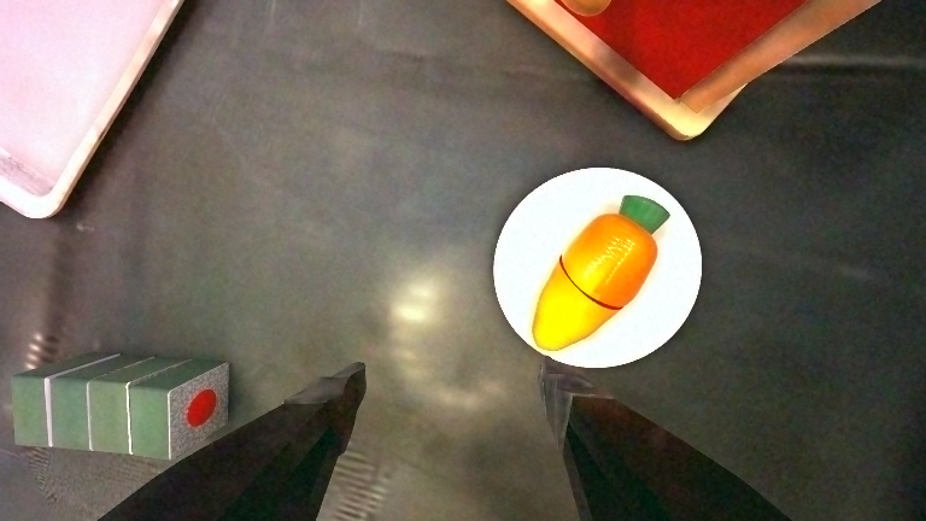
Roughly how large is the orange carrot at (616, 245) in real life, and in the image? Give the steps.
True span ≈ 4.8 cm
Edge pixels: (588, 295), (644, 196)
Span in the image = sqrt((644 - 588)^2 + (295 - 196)^2) = 114 px
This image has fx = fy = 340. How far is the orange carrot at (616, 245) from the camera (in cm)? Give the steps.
Depth = focal length * true span / span in the image = 340 * 4.8 / 114 = 14.3 cm
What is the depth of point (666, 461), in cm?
7.1
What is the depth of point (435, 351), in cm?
18.9
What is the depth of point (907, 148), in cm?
16.0
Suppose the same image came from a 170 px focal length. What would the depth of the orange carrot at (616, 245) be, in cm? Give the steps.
Depth = focal length * true span / span in the image = 170 * 4.8 / 114 = 7.2 cm
